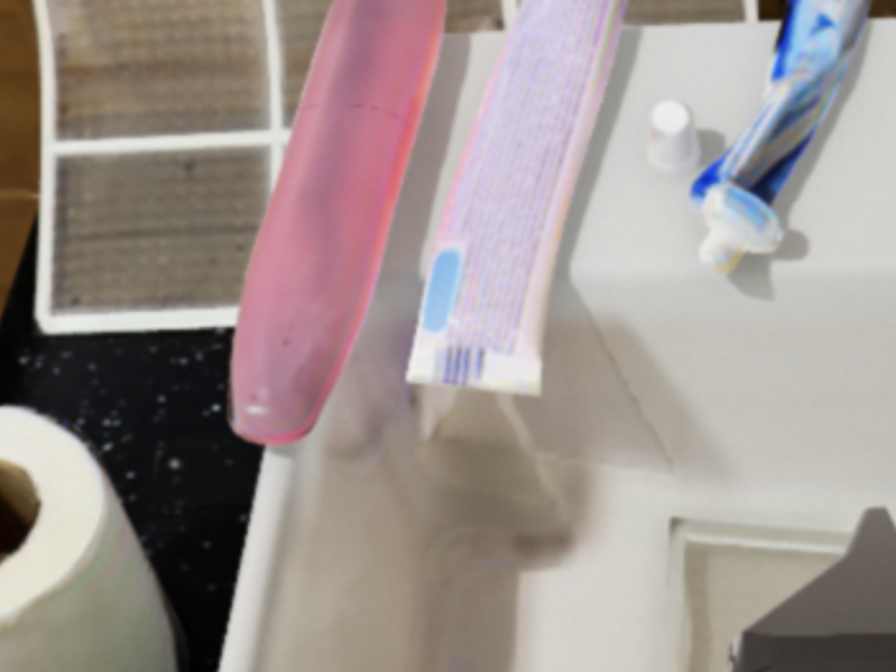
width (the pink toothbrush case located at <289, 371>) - 1.3 inches
